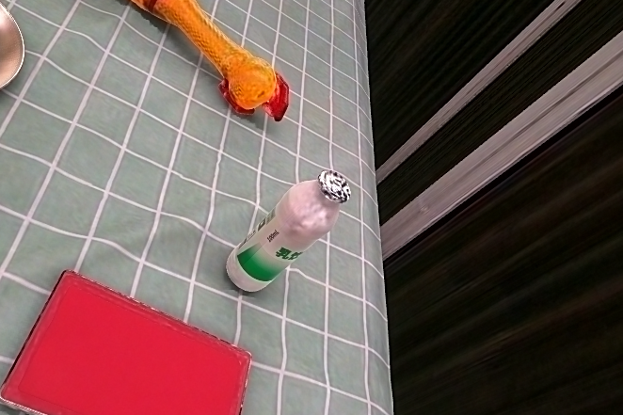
- What does the white bottle @ (282, 223) measure across, in cm? No need to be exact. Return JSON.
- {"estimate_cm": 3}
